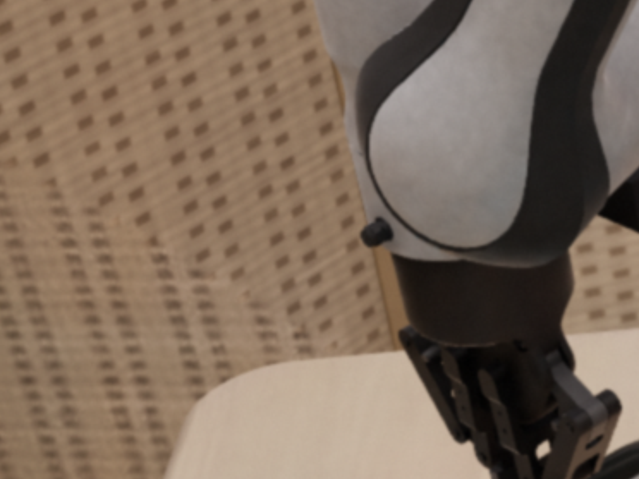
Operator: Depth reading at pixel x=428, y=299? In feet, please.
Robot: I'd say 3.8 feet.
Operator: What depth would a depth sensor at the camera report for pixel x=476, y=407? In feet, please.
Robot: Around 4.0 feet.
Operator: Estimate the distance between the camera and pixel x=600, y=187. In feet, please.
Robot: It's roughly 3.3 feet from the lens.
Operator: More than 10 feet between the camera and pixel x=117, y=145? True or false?
Robot: False
Operator: Is pixel x=492, y=169 further away from the camera than pixel x=73, y=328? True or false?
Robot: False
Operator: Quick one: depth of pixel x=296, y=275? In feet, please.
Robot: About 6.6 feet.
Operator: If I drew a straight line from pixel x=492, y=169 to pixel x=117, y=145, how long would it be? In feet, please.
Robot: Somewhere around 3.1 feet.
